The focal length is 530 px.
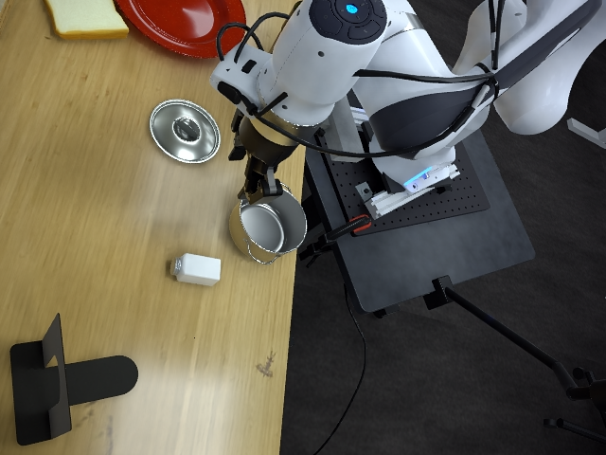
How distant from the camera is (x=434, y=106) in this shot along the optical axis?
0.511 meters

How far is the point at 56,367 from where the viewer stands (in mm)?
652

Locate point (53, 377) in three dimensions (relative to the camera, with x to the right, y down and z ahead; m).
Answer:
(-0.306, 0.184, 0.647)

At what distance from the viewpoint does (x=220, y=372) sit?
75.8 centimetres

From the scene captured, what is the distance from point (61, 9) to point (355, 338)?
1.443 meters

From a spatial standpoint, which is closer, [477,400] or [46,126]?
[46,126]

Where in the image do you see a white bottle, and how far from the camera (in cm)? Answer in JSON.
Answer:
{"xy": [207, 270], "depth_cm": 77.0}

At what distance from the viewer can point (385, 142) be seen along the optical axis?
21.47 inches

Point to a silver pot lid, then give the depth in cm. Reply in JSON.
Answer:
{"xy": [202, 137], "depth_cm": 88.4}

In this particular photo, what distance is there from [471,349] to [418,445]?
19.87 inches

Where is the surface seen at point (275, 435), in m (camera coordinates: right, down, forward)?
(-0.040, 0.301, 0.764)

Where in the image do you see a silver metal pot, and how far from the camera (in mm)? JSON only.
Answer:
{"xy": [250, 227], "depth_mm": 875}

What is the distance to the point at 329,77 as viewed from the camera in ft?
1.598

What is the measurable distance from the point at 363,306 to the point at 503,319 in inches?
60.83

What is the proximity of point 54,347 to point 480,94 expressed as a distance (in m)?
0.517

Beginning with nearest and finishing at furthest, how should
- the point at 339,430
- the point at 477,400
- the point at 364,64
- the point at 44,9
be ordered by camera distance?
1. the point at 364,64
2. the point at 44,9
3. the point at 339,430
4. the point at 477,400

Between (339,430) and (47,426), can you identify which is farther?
(339,430)

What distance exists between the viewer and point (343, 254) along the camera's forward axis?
42.82 inches

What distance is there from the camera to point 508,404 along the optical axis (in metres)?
2.193

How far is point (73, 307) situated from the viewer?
0.691 metres

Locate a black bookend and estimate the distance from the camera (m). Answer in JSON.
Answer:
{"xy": [74, 383], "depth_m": 0.656}
